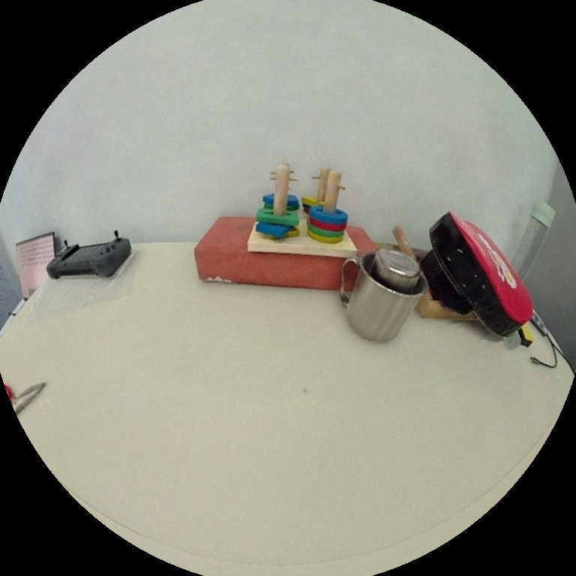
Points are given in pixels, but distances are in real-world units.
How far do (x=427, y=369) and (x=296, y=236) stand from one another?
0.696 feet

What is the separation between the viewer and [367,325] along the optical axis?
192mm

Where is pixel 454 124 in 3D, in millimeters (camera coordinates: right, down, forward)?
(299, -294, 197)

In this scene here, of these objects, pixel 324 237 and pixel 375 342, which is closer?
pixel 375 342

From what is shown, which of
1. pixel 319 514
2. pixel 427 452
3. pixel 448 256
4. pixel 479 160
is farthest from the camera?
pixel 479 160

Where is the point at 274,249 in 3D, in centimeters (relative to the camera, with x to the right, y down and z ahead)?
(-1.5, -4.3, 22.5)

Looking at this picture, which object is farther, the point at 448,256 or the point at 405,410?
the point at 448,256

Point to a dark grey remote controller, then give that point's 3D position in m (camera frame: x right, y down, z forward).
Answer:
[81, 256], at (-0.375, -0.056, 0.238)

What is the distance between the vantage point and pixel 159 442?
0.343 feet

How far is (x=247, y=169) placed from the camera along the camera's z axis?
28.3 centimetres

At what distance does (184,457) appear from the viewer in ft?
0.330

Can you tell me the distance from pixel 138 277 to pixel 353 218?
0.365m

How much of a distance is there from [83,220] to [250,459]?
57.3 centimetres

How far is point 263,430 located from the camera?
0.420 ft

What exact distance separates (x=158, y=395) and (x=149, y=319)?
96mm

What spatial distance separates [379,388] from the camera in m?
0.160

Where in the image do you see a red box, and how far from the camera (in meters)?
(225, 250), 0.228 meters

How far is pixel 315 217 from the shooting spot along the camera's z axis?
0.720 ft

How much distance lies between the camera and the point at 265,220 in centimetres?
22.1

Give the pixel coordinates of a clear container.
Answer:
(520, 262)
